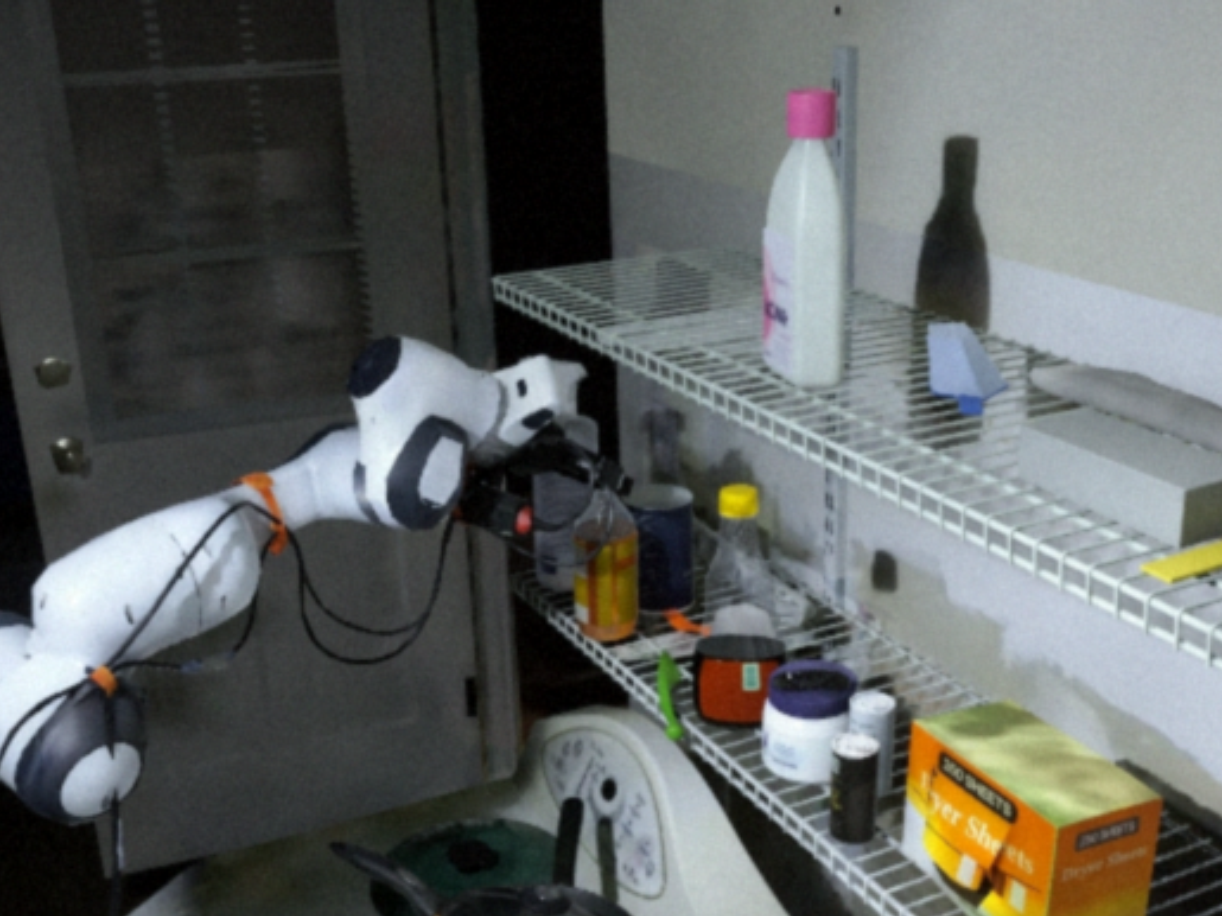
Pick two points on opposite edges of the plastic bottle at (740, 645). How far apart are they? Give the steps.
Actual span ~ 21.9 cm
Endpoints: (735, 728), (749, 517)
Span in the image = sqrt((749 - 735)**2 + (728 - 517)**2) = 211 px
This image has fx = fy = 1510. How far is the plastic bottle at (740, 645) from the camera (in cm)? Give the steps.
Distance = focal length * actual span / span in the image = 1510 * 21.9 / 211 = 156.7 cm
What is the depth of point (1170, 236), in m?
1.276
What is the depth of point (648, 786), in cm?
175.7
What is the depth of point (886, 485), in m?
1.716
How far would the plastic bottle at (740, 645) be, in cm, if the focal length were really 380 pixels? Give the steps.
Distance = focal length * actual span / span in the image = 380 * 21.9 / 211 = 39.4 cm
